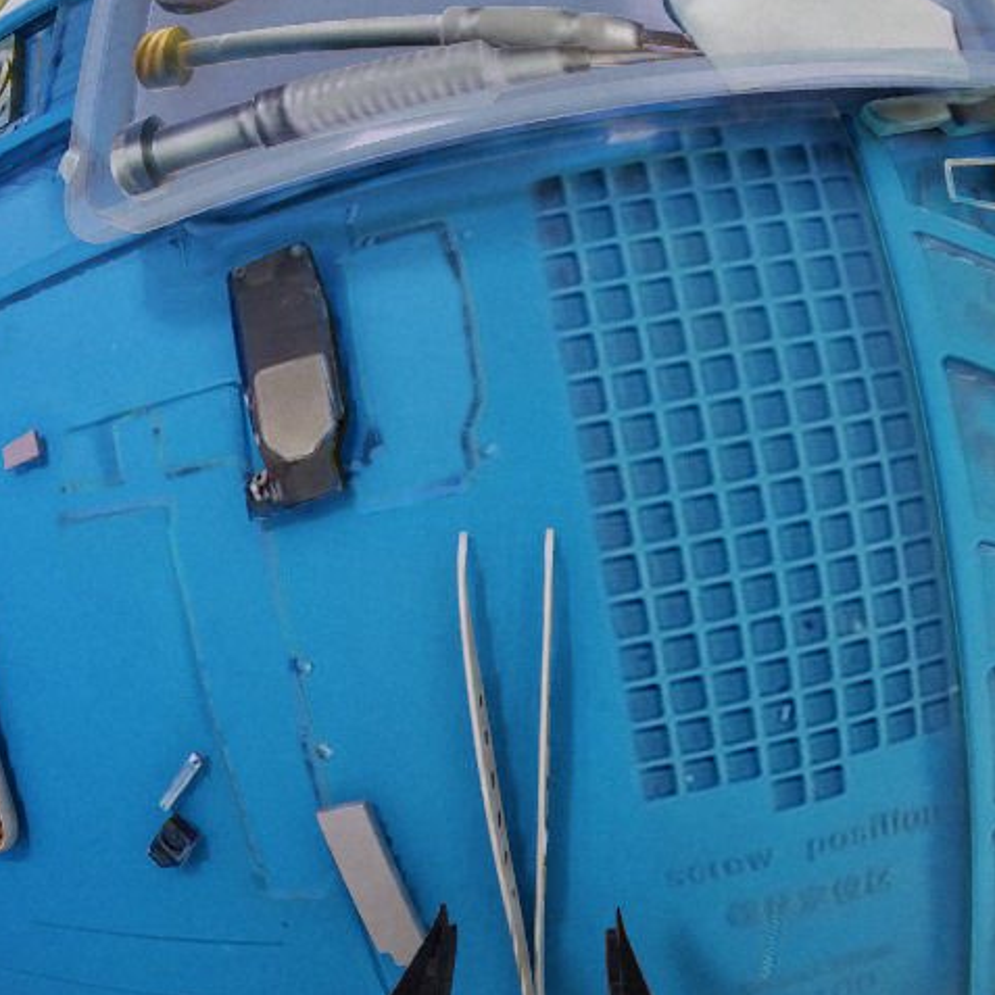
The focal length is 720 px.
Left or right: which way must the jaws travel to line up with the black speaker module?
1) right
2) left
2
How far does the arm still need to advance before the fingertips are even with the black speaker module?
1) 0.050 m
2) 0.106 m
1
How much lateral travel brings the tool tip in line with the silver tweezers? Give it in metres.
Left: 0.010 m.
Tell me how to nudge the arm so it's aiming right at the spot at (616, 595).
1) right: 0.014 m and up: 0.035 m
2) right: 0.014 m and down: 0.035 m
1
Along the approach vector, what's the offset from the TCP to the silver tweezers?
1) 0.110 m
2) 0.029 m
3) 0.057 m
2
